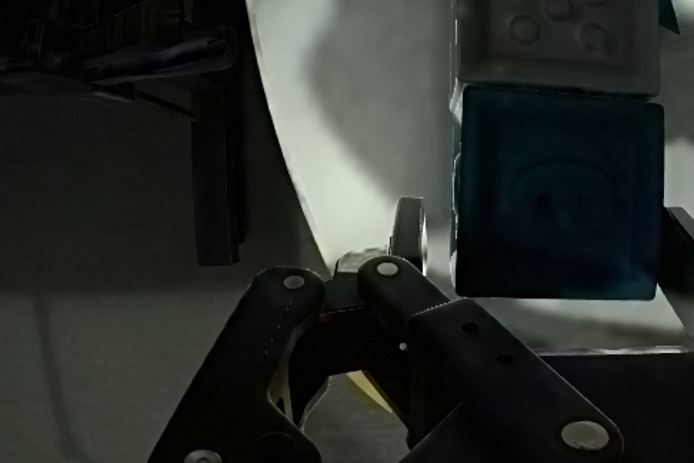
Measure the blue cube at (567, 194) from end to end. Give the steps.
Physical size ≈ 5.8 cm
Opposite edges: (451, 191), (663, 197)
Size in the image = √((663 − 451)² + (197 − 191)²) = 212 px
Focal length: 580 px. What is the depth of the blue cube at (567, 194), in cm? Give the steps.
Distance from the camera = focal length × physical size / size in the image = 580 × 5.8 / 212 = 15.9 cm
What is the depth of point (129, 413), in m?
0.955
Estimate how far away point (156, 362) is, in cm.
94.7
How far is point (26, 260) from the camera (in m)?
0.926
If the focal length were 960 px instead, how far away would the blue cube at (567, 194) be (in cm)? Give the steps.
Distance from the camera = focal length × physical size / size in the image = 960 × 5.8 / 212 = 26.3 cm
